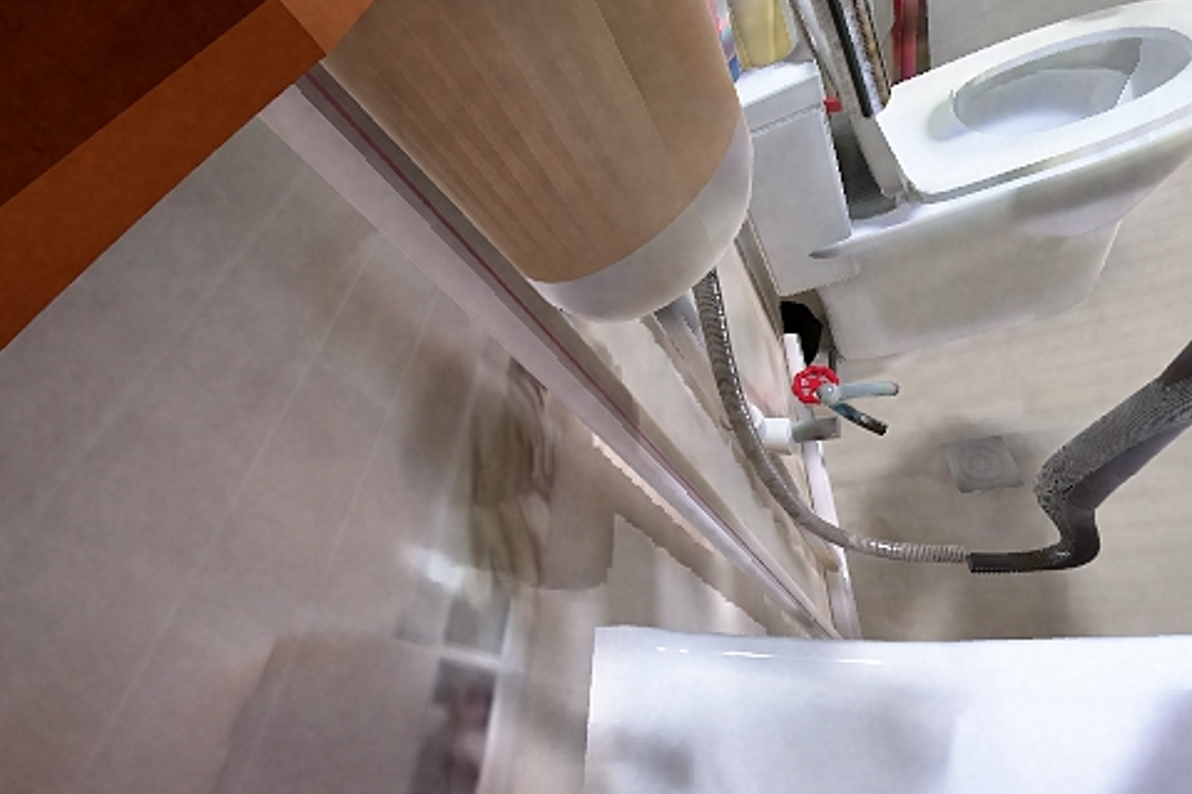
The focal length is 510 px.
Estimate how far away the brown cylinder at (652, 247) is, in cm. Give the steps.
Actual span: about 4.9 cm
Endpoints: (574, 313), (751, 166)
Span in the image = sqrt((751 - 574)^2 + (313 - 166)^2) = 230 px
Depth = focal length * actual span / span in the image = 510 * 4.9 / 230 = 10.9 cm
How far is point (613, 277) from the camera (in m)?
0.101
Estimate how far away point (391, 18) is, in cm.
6.3
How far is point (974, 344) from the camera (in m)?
1.091
